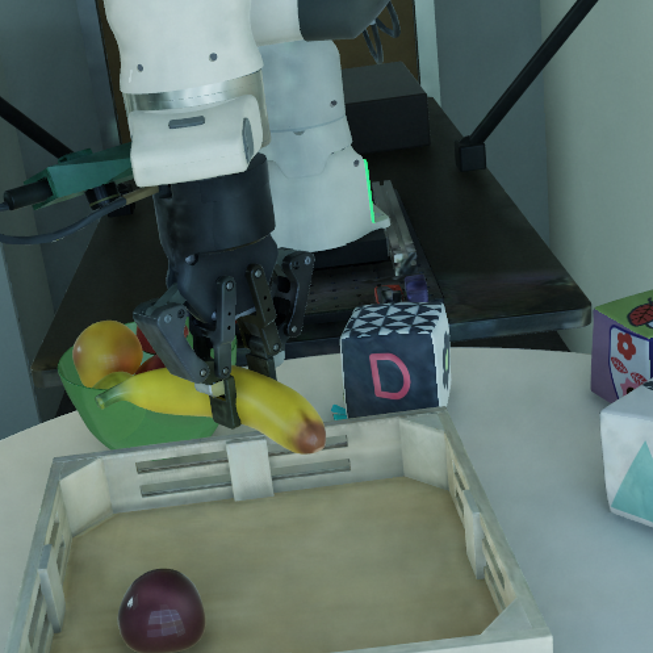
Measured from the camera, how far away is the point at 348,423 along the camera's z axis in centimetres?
85.4

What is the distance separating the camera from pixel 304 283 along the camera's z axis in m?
0.769

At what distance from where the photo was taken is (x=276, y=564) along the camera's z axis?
778mm

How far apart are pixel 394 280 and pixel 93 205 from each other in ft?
2.014

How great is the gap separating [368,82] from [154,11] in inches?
57.66

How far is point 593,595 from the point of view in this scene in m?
0.726

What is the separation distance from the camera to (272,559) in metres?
0.784

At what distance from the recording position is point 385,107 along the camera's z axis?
6.264ft

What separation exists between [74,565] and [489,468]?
12.67 inches

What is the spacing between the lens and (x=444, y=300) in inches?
49.96

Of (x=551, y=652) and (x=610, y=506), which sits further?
(x=610, y=506)

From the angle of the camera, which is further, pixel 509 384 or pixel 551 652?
pixel 509 384

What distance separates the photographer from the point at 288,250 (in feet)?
2.541

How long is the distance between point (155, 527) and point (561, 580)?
11.47 inches

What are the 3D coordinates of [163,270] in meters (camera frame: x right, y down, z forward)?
(-0.214, -0.074, 1.477)

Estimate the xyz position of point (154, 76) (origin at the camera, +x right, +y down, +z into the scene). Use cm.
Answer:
(-10.0, -14.4, 65.1)

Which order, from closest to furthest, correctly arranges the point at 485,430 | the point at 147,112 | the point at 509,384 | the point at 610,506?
the point at 147,112 → the point at 610,506 → the point at 485,430 → the point at 509,384

